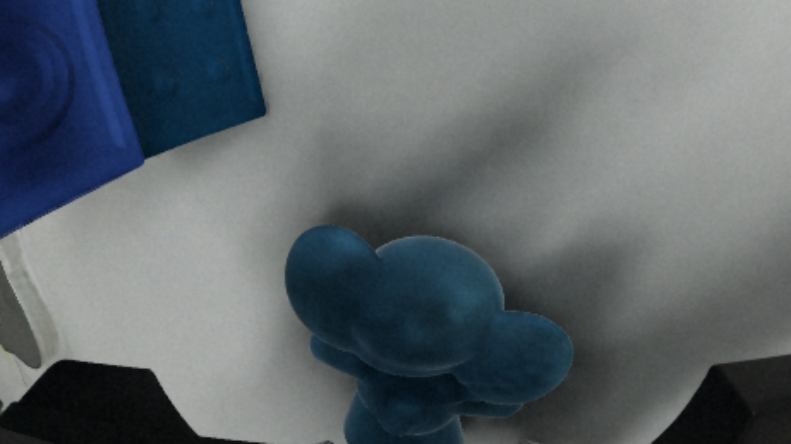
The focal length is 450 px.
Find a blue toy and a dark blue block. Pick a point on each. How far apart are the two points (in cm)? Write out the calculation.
Blue toy: pixel (398, 326), depth ≈ 10.1 cm
Dark blue block: pixel (187, 36), depth ≈ 10.1 cm
Offset across the image ≈ 9.3 cm
Depth offset = 10.1 - 10.1 = 0.0 cm
Total distance = sqrt(offset across the image^2 + depth offset^2) = sqrt(9.3^2 + 0.0^2) = 9.3 cm
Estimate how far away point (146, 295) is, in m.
0.205
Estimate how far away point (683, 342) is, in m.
0.118
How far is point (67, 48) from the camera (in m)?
0.069
